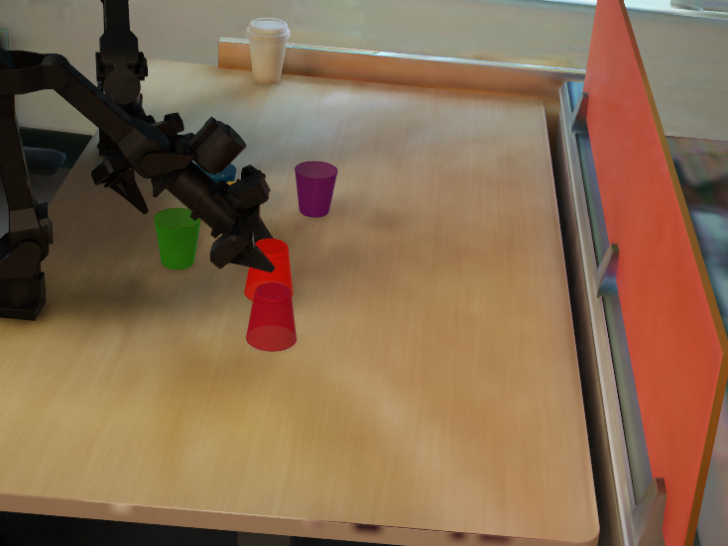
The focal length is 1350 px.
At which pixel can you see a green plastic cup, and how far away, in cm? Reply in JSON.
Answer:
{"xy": [181, 253], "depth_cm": 217.6}

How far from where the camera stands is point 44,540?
269.3cm

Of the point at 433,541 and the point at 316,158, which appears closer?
the point at 433,541

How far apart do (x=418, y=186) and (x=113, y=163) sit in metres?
0.66

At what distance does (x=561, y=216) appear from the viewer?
275.4 cm

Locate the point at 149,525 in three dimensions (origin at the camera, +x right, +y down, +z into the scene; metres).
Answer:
(-0.439, 0.517, 2.753)

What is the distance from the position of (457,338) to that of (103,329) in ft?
1.76

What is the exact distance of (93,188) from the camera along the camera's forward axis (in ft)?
8.03

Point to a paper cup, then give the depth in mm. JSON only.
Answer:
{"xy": [271, 69], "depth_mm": 2952}

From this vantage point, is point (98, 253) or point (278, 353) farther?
point (98, 253)

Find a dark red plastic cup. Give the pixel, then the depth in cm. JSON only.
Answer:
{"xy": [264, 327], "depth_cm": 198.3}

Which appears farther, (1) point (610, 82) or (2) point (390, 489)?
(1) point (610, 82)

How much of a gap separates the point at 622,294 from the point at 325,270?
1.635 ft

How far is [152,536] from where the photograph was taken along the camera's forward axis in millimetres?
2724

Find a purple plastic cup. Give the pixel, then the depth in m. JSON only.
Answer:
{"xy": [314, 177], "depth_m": 2.425}

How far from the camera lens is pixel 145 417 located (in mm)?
1828

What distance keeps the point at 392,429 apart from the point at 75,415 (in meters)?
0.43

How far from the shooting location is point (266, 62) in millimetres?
2940

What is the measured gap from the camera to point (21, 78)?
1840mm

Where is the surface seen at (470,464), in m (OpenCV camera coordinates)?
(0.141, 0.253, 1.781)

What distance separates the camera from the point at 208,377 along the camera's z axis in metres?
1.93
